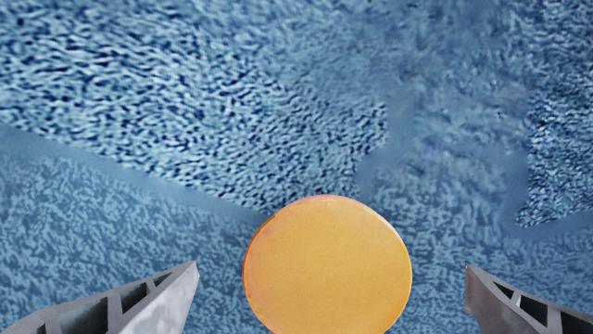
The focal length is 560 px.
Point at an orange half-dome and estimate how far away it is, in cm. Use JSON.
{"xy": [287, 264], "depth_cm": 13.1}
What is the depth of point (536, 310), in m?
0.10
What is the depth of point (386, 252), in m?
0.13
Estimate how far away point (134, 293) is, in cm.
10.3
